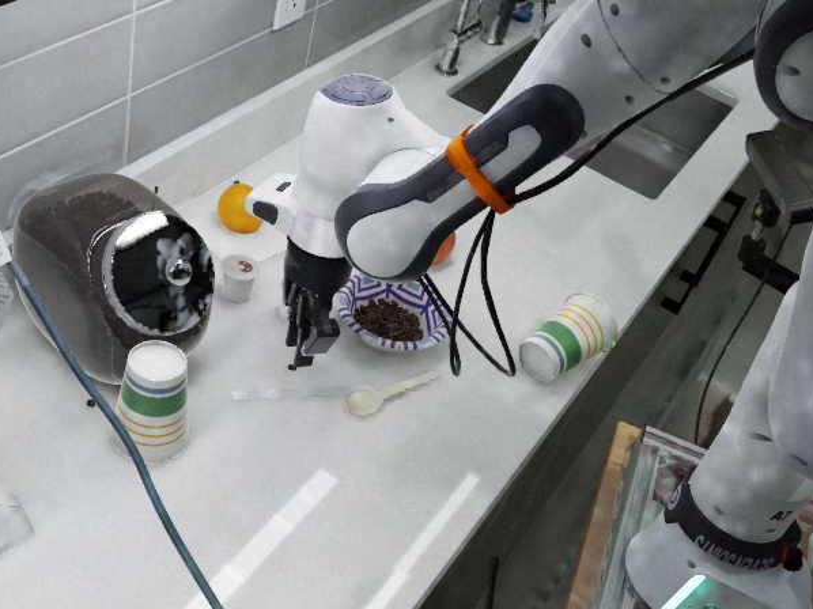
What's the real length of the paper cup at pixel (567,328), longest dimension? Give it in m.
Probably 0.13 m.
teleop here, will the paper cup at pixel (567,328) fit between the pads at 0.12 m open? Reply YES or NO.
YES.
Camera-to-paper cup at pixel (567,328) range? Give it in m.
I'd estimate 1.32 m.
